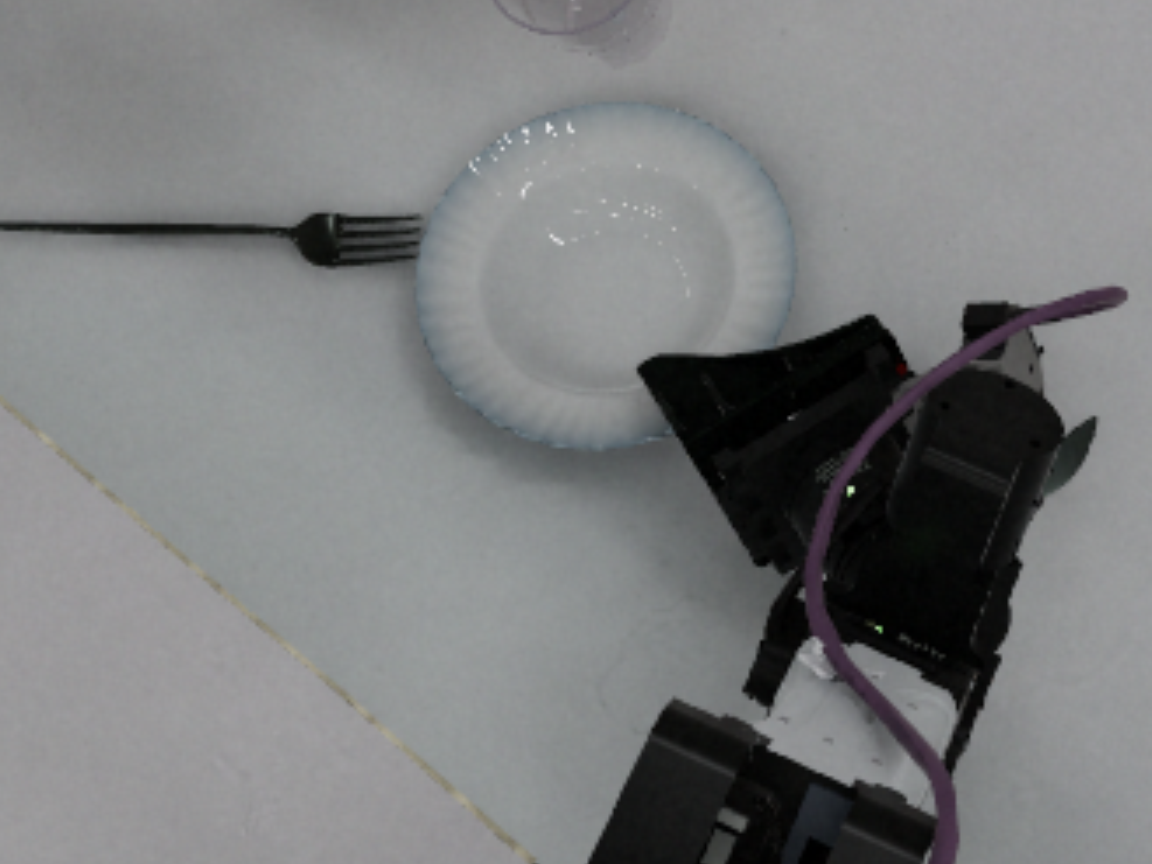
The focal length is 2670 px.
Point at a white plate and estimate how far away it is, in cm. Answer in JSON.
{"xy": [544, 246], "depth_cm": 130.2}
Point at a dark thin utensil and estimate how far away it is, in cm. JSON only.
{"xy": [320, 229], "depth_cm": 130.9}
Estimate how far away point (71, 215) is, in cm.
131.5
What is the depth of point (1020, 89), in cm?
134.8
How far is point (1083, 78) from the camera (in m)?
1.351
